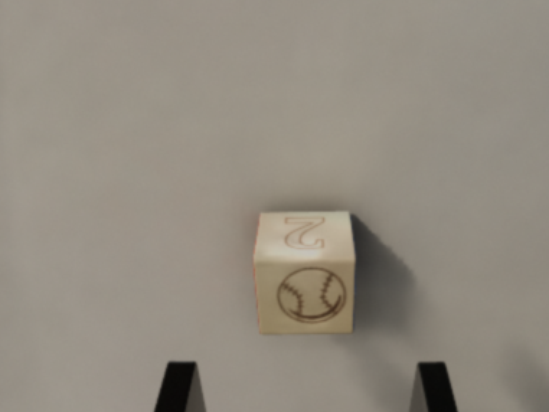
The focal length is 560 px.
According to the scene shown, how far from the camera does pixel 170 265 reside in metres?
0.20

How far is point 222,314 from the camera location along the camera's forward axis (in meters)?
0.21

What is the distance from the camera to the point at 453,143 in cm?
17.4

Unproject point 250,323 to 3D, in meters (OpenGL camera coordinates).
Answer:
(-0.010, -0.045, -0.212)

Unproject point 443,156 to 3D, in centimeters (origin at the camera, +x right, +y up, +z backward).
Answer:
(5.5, 1.7, -17.6)

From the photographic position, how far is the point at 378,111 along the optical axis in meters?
0.17

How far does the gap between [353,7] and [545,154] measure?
81mm

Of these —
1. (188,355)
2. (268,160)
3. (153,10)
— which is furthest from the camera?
(188,355)

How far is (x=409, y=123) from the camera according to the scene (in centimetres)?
17.2

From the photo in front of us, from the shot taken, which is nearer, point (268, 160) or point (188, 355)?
point (268, 160)

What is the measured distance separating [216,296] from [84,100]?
8.6cm

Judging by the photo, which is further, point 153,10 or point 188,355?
point 188,355

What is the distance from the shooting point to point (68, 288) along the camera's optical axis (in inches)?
8.23

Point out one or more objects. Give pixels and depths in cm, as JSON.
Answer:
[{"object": "letter block", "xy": [298, 255], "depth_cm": 16.2}]

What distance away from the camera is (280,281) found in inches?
6.49

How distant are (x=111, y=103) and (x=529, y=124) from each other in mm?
135

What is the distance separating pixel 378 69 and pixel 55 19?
0.10 metres

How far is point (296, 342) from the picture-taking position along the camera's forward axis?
215mm
